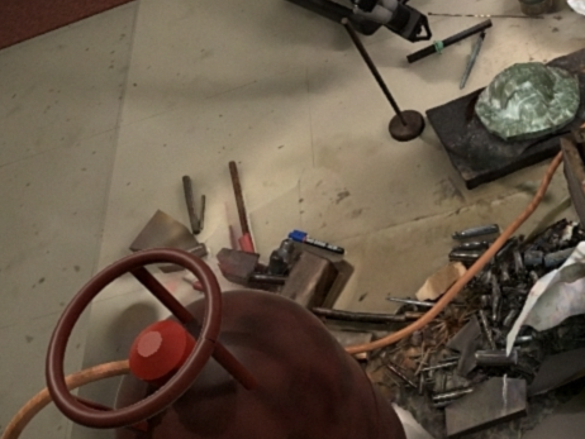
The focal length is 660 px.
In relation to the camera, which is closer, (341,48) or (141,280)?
(141,280)

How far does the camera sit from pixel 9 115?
235.7cm

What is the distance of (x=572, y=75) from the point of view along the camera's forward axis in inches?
55.80

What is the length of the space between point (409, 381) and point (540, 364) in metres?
0.239

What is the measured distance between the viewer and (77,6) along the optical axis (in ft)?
8.500

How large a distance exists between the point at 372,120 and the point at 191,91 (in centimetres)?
63.0

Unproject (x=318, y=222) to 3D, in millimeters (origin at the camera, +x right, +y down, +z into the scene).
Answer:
(65, 8, 1552)

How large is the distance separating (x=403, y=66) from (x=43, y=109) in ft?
4.009

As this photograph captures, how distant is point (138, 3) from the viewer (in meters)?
2.463

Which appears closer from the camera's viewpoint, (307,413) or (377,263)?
(307,413)

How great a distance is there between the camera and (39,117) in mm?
2281

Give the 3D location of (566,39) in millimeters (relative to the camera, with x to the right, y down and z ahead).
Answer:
(669, -438, 1563)

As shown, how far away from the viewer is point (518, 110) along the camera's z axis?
1384 millimetres

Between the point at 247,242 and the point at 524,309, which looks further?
the point at 247,242

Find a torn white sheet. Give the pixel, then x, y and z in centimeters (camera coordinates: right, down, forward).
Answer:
(557, 299), at (47.6, 14.3, 113.1)

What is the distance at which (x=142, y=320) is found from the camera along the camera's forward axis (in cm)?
159.8

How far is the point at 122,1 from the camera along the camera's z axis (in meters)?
2.489

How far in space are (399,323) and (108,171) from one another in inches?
41.06
